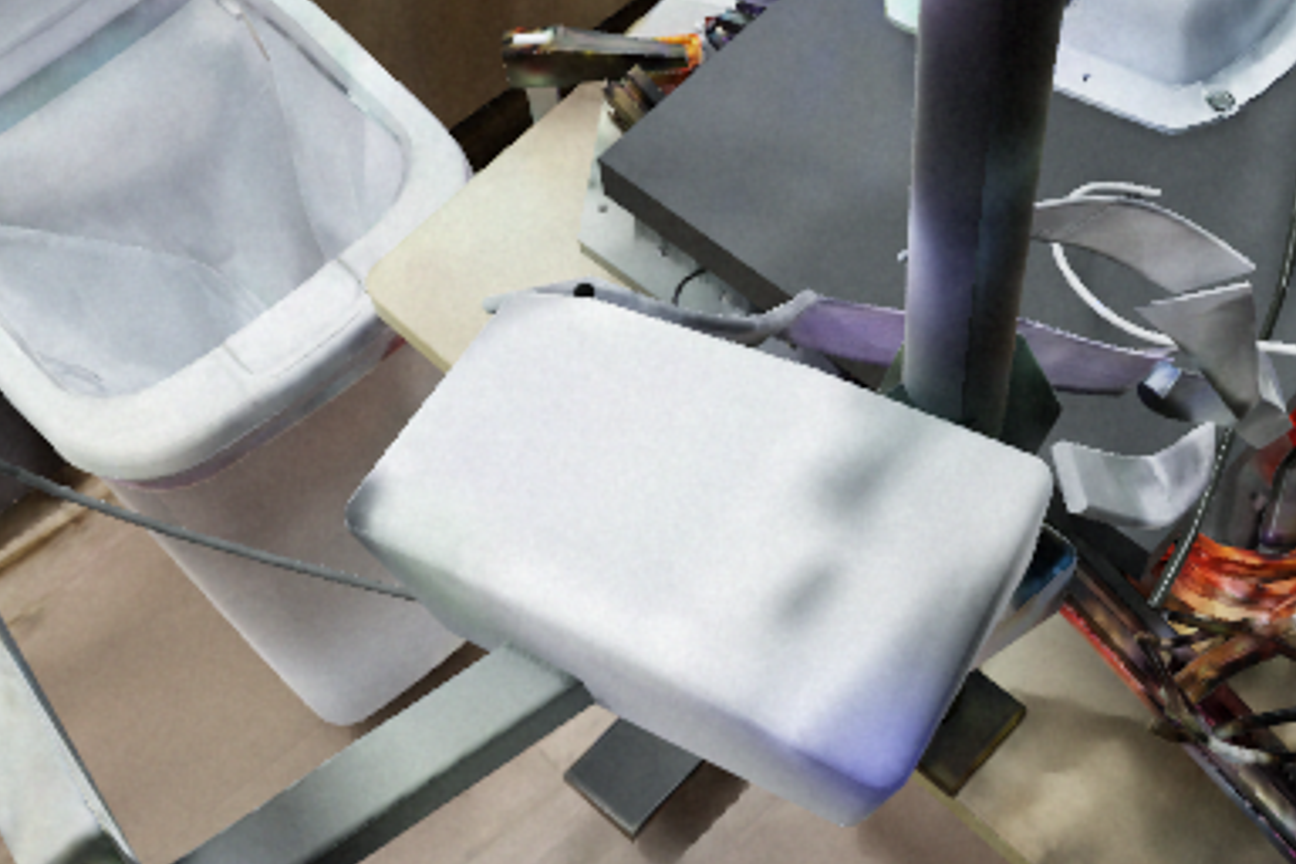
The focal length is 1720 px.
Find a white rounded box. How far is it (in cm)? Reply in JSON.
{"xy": [815, 531], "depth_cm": 40.5}
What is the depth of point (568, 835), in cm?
144.7
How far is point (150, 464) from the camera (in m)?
1.005
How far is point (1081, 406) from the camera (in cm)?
69.9
